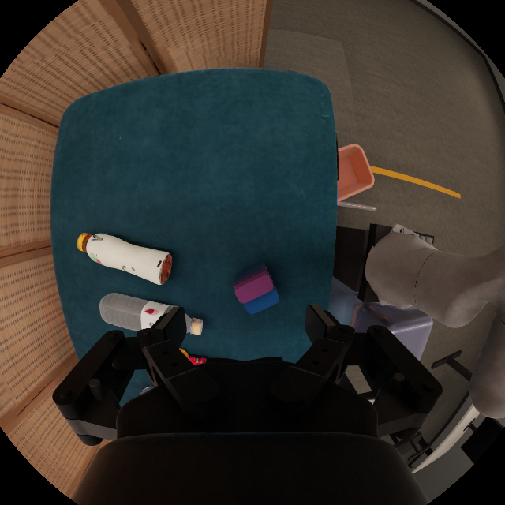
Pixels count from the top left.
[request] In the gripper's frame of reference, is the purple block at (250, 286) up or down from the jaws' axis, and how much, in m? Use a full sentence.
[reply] In the tool frame, the vertical correction needed to align with the purple block at (250, 286) is 0.03m down.
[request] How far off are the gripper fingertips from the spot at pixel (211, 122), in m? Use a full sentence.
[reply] The spot at pixel (211, 122) lies roughly 0.38m from the fingertips.
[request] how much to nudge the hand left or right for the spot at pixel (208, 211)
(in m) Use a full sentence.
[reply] Measured left/right from the fingertips, the spot at pixel (208, 211) sits 0.07m to the left.
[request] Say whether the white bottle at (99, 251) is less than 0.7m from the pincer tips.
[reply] yes
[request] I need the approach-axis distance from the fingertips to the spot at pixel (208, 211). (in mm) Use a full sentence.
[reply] The approach-axis offset between the TCP and the spot at pixel (208, 211) is 260mm.
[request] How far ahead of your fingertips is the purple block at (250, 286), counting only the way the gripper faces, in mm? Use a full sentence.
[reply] Moving straight along its axis, the tool tip reaches the level of the purple block at (250, 286) after 187mm.
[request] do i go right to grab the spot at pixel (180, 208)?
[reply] no
